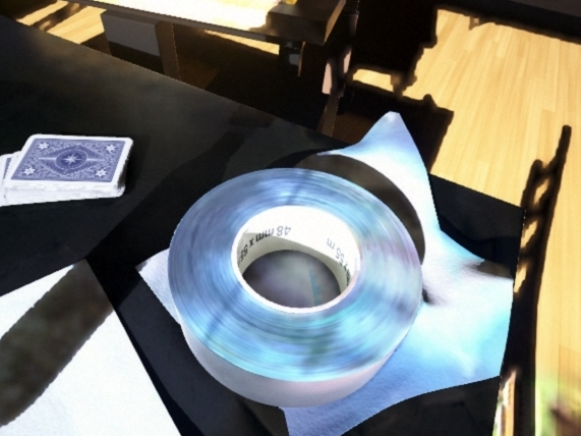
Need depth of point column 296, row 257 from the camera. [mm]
288 mm
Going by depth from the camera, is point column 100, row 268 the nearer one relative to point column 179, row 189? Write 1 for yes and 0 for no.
1
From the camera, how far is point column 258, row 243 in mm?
271 mm
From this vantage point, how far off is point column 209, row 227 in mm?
240 mm
